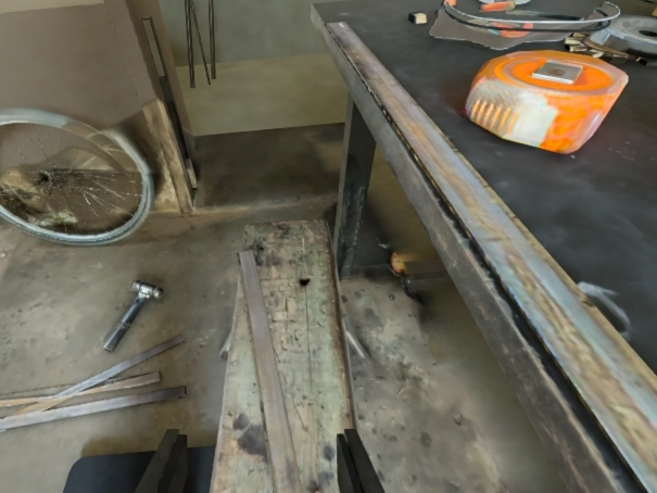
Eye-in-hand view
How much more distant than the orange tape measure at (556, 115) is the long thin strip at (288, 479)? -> 0.153 metres
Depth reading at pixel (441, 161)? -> 0.238 metres
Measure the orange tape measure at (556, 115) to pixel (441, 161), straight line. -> 0.076 metres
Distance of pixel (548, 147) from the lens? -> 0.252 metres
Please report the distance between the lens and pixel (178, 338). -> 1.018 metres
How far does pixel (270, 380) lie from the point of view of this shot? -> 0.448 metres
